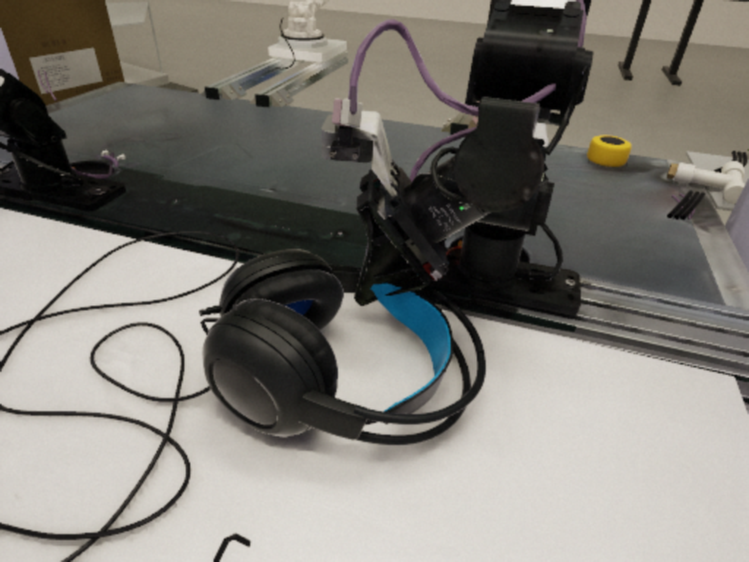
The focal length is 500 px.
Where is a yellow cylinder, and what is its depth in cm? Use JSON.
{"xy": [607, 155], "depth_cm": 83.6}
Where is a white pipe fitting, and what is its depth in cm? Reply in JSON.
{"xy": [688, 173], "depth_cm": 78.7}
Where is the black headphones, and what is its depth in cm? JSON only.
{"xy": [283, 315], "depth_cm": 35.7}
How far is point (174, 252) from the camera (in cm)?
59.2
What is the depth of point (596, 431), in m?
0.41
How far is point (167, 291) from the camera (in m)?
0.53
